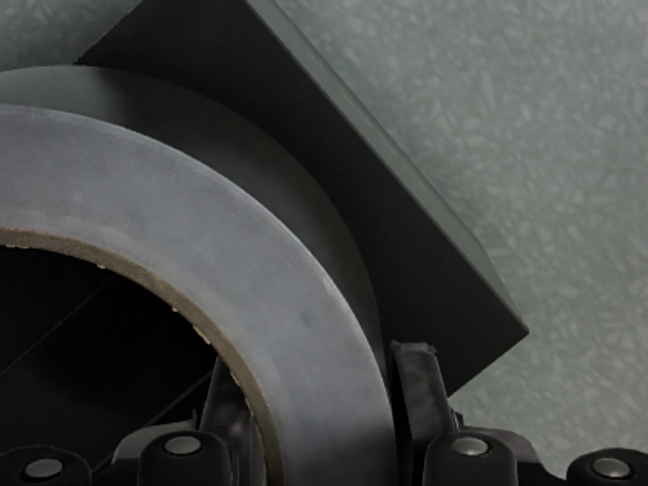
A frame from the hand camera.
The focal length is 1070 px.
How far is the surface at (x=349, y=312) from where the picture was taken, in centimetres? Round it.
16 cm
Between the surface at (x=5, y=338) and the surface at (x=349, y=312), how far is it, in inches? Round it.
4 in
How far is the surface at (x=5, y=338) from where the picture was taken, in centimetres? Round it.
22 cm
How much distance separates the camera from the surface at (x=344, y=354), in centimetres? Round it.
16 cm
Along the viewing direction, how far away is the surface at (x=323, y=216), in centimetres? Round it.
18 cm
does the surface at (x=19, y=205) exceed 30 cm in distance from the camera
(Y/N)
N
